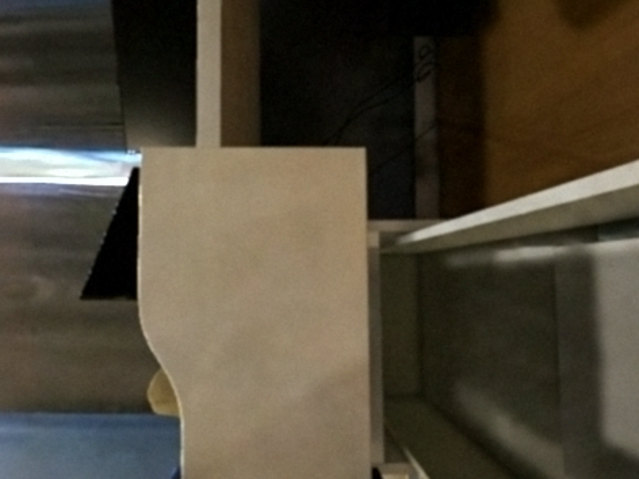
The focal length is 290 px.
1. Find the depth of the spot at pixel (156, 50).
approx. 921 mm
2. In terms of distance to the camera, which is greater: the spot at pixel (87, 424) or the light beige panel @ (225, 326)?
the spot at pixel (87, 424)
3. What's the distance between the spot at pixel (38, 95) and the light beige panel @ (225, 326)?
approx. 1459 mm
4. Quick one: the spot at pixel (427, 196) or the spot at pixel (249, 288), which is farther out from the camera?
the spot at pixel (427, 196)
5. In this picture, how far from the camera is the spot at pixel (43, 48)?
approx. 1005 mm
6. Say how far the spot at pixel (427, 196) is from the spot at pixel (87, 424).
approx. 1627 mm
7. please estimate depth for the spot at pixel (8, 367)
approx. 896 mm
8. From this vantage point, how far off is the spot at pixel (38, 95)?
approx. 996 mm
